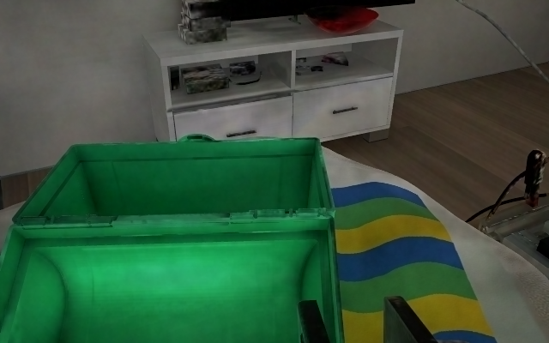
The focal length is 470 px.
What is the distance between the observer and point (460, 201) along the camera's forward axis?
6.584ft

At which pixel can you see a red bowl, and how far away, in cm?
(346, 23), 201.6 cm

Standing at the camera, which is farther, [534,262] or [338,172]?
[534,262]

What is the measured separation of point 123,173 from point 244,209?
73mm

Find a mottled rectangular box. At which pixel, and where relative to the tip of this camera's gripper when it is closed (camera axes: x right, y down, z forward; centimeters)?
[194, 82], offset (-37.4, -43.8, 188.9)

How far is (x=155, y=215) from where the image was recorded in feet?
0.666

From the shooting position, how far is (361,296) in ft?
0.809

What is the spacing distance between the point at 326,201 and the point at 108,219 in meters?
0.095

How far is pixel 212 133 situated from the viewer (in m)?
2.053

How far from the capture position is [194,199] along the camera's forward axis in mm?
281

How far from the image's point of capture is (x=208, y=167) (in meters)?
0.271

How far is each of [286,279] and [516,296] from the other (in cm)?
12.3

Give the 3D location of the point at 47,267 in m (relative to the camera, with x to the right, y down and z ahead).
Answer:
(-0.101, 0.043, 0.212)

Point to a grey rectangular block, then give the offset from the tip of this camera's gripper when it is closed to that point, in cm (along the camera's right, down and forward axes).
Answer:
(224, 20), offset (-23.6, -68.6, 181.7)

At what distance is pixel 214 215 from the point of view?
0.202m

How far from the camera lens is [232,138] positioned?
2106mm

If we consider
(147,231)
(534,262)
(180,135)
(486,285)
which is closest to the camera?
(147,231)

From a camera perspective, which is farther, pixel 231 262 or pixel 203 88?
pixel 203 88

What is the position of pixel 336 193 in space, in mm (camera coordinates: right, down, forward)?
(42, 15, 323)

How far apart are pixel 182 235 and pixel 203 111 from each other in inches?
71.63

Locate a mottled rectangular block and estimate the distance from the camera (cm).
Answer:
(209, 36), 198.9 cm
